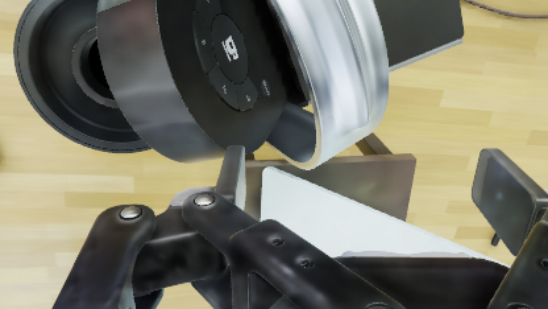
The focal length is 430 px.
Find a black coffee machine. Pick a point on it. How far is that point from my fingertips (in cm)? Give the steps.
Where the fingertips would meet: at (355, 154), depth ≈ 17.2 cm
Black coffee machine: at (153, 13), depth ≈ 16.7 cm
Forward = object depth - fingertip depth = 16.7 - 17.2 = -0.5 cm
Right of the fingertips ≈ -7.9 cm
Down from the fingertips ≈ -5.5 cm
Total distance = √(forward² + right² + down²) = √((-0.5)² + (-7.9)² + (-5.5)²) = 9.6 cm
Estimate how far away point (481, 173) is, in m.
0.155
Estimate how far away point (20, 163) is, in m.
0.566
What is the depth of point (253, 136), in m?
0.225
